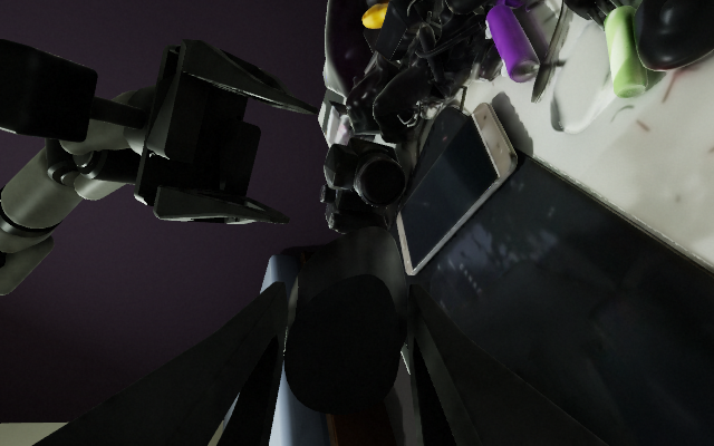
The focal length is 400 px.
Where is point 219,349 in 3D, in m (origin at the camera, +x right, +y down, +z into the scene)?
(-0.026, 0.023, 0.075)

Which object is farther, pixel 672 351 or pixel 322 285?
pixel 672 351

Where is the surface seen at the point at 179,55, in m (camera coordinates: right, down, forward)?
(-0.107, -0.101, 0.243)

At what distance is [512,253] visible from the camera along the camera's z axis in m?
0.26

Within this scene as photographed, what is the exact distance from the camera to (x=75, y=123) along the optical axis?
0.22m

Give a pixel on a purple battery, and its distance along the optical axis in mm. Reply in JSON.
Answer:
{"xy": [521, 66], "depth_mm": 261}

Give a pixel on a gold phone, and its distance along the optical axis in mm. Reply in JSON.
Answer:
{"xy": [466, 155], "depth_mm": 310}

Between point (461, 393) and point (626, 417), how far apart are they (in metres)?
0.17

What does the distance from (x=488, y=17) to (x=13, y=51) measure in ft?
0.95

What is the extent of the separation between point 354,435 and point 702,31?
1832 mm

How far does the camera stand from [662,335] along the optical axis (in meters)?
0.17

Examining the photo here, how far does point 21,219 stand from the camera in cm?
42.4

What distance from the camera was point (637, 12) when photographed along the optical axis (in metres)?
0.20

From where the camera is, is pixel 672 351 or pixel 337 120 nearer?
pixel 672 351

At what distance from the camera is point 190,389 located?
6.2cm

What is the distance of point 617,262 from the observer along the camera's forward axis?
0.20 meters

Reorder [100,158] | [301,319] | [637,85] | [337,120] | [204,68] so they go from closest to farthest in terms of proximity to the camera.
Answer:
[301,319]
[637,85]
[204,68]
[100,158]
[337,120]

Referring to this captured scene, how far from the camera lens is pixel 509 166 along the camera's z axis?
0.27 m

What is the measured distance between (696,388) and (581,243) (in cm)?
8.0
